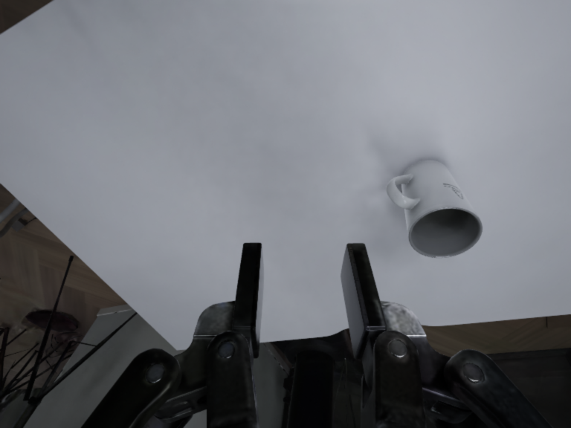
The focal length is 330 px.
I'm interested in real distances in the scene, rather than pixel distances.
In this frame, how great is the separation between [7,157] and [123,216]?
22.0cm

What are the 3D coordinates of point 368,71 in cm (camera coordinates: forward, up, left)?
(41.8, 18.3, -10.7)

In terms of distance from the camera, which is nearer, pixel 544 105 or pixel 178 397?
pixel 178 397

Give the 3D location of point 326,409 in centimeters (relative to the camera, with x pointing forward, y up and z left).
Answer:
(151.0, -90.9, -18.8)

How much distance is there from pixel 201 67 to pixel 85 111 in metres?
0.213

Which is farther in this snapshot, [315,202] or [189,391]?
[315,202]

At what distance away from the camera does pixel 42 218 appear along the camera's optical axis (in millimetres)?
682

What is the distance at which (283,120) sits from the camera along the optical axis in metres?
0.475

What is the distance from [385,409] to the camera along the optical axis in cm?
7.9

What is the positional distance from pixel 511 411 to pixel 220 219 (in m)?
0.566

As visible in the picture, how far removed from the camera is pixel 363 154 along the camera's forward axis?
0.492 meters

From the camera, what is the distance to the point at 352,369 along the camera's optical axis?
6.003 ft

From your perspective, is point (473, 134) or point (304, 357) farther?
point (304, 357)

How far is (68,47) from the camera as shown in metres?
0.451

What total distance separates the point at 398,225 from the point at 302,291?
266mm

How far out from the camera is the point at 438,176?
1.432 ft

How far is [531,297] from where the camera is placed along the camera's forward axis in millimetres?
633
